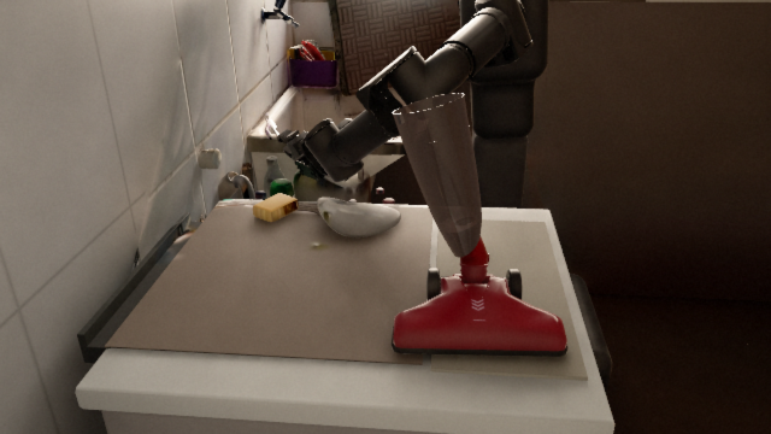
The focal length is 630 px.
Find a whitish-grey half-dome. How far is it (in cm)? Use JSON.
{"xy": [348, 215], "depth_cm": 116.7}
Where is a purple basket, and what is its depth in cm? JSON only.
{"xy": [310, 71], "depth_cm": 204.5}
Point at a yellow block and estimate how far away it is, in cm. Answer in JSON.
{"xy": [288, 204], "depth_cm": 122.4}
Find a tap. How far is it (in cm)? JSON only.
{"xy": [276, 11], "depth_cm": 176.1}
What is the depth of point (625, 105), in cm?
212.4
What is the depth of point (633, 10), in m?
1.990
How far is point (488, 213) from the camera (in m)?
1.237
